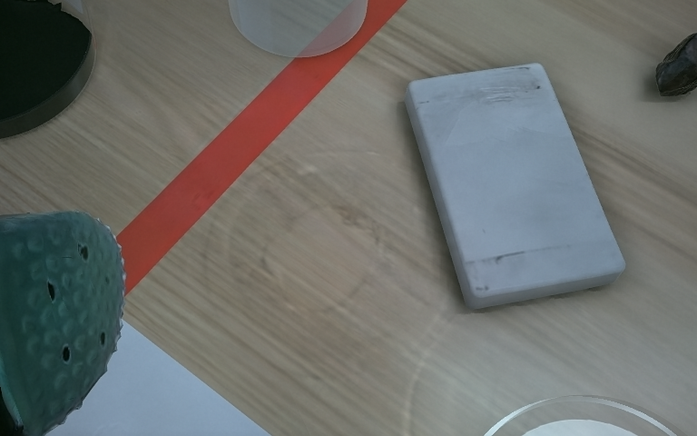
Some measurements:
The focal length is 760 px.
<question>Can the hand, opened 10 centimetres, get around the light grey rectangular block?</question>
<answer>Yep.</answer>
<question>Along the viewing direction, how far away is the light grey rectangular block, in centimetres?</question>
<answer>Estimated at 31.5 centimetres.</answer>
